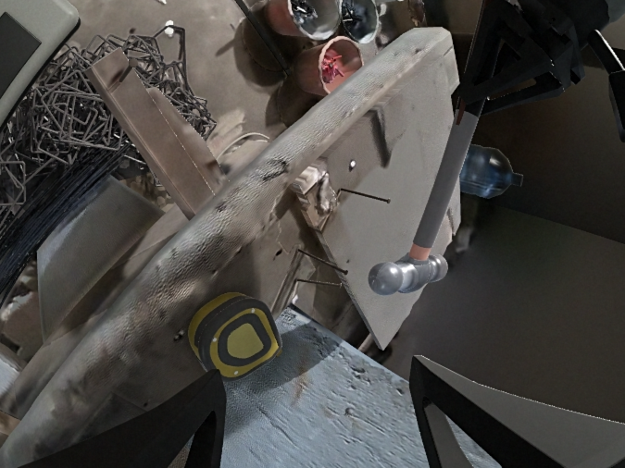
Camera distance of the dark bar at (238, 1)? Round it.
110 cm

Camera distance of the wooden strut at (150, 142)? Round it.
26 cm

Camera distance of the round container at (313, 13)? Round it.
122 cm

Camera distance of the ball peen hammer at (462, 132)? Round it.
25 cm

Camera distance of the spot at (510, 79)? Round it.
20 cm

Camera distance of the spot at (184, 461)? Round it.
22 cm

